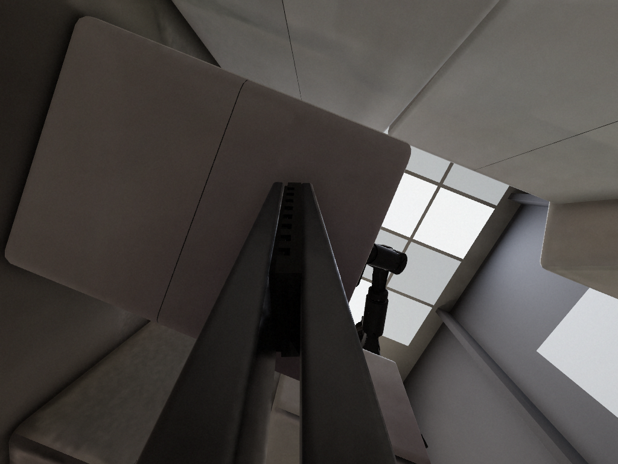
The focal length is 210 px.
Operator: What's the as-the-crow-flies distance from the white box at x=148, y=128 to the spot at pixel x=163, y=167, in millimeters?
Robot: 17 mm.
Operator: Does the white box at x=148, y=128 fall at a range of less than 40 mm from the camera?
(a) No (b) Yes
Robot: (a)
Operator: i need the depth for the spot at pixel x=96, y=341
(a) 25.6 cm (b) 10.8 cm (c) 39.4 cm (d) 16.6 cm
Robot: (d)
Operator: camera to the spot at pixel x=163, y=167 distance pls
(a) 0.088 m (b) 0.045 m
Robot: (a)
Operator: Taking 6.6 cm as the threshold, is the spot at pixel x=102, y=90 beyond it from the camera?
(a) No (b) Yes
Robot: (b)
